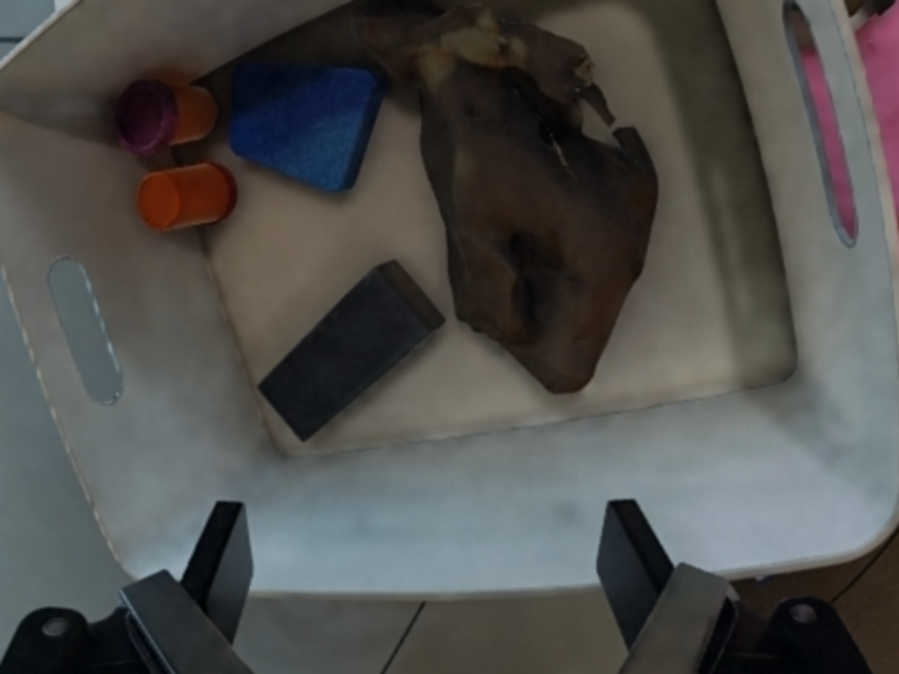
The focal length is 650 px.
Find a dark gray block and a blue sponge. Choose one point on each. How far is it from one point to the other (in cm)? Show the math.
Dark gray block: at (330, 368), depth ≈ 39.1 cm
Blue sponge: at (324, 108), depth ≈ 35.3 cm
Gap across the image ≈ 14.9 cm
Depth gap = 39.1 - 35.3 = 3.8 cm
Distance = √(gap across the image² + depth gap²) = √(14.9² + 3.8²) = 15.4 cm
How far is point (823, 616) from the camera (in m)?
0.094
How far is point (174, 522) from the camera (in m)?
0.372
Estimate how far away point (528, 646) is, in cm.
109.8
